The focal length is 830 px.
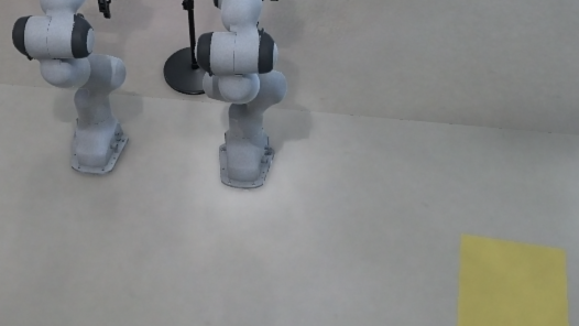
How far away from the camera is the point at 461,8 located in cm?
324.6

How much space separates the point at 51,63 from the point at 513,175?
151.9 cm

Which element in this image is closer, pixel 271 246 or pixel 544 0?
pixel 271 246

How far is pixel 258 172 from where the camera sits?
270.5cm

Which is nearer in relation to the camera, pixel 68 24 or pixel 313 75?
pixel 68 24

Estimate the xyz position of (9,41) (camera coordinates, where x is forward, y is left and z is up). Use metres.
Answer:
(3.081, 1.049, 0.455)

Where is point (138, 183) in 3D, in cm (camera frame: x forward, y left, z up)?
(271.3, 49.6, -6.7)

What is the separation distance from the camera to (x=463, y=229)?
8.666 ft

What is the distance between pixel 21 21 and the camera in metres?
2.19

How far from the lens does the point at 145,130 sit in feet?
9.34

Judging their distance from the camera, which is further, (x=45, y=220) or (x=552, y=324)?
(x=45, y=220)

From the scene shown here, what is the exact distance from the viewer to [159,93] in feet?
9.67

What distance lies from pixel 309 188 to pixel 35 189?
0.89 metres

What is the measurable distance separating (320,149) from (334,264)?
0.45 meters

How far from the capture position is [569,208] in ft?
8.86

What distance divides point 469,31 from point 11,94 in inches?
67.24

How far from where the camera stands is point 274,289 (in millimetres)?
2498
